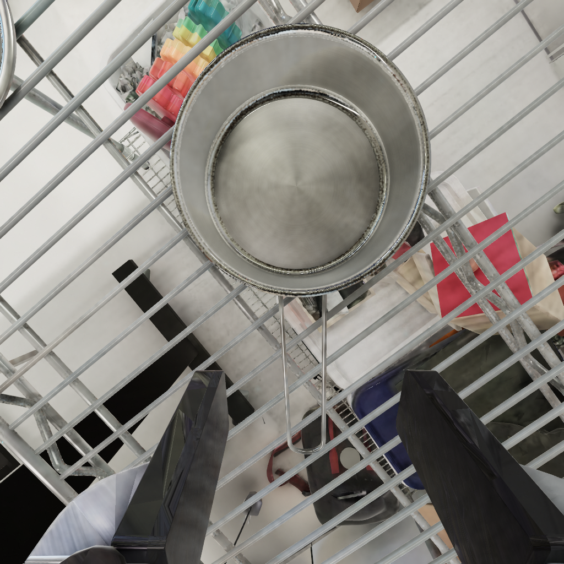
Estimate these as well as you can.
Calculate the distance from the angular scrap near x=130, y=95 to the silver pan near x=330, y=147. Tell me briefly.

Estimated: 615 mm.

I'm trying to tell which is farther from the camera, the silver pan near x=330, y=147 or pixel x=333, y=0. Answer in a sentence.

Pixel x=333, y=0 is further away.

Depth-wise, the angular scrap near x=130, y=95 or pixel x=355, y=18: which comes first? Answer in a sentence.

The angular scrap near x=130, y=95 sits closer.

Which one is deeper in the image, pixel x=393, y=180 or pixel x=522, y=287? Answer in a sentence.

Pixel x=522, y=287 sits farther back.

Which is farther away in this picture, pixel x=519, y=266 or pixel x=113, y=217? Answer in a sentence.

I'd go with pixel x=113, y=217.

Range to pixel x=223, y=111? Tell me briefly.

113 mm or so.

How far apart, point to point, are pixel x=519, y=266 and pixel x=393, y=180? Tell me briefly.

Roughly 80 mm.

